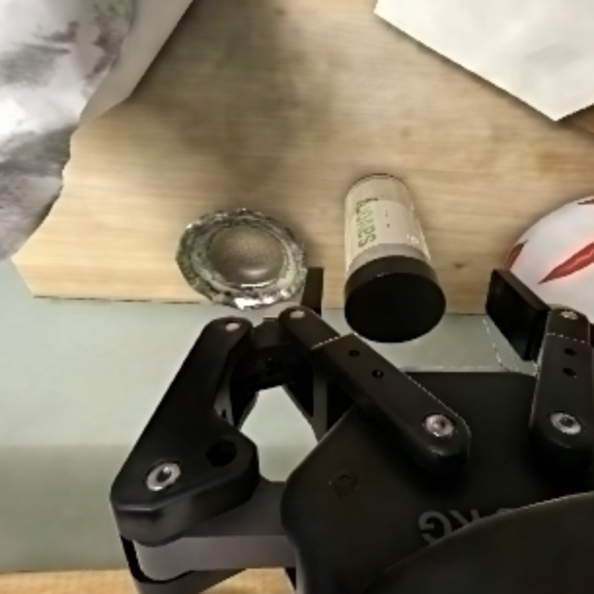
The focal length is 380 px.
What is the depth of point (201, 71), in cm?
21.3
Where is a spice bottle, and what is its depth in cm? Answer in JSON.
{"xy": [394, 217], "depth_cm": 21.0}
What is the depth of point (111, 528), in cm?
20.2
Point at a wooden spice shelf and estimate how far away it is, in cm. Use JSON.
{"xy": [94, 585], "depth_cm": 13.5}
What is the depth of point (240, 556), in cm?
6.6
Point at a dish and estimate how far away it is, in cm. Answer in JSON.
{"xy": [221, 269], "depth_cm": 28.7}
